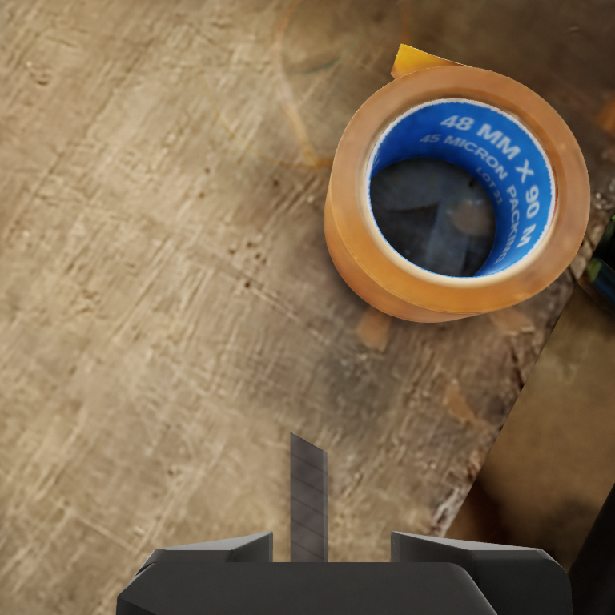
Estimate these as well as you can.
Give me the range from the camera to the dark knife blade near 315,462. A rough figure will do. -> Approx. 19 cm.
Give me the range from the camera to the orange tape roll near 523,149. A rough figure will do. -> Approx. 17 cm.
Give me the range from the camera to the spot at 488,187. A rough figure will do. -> Approx. 20 cm.
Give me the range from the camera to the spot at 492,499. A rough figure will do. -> Approx. 45 cm.
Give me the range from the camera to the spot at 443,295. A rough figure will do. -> Approx. 16 cm.
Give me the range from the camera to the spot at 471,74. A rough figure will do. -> Approx. 17 cm.
